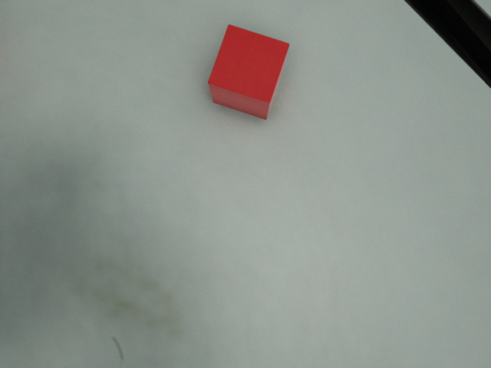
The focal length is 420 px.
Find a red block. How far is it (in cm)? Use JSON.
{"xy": [236, 75], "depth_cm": 25.1}
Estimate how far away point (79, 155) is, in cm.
28.6
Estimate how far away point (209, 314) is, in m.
0.275
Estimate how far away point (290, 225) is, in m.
0.281
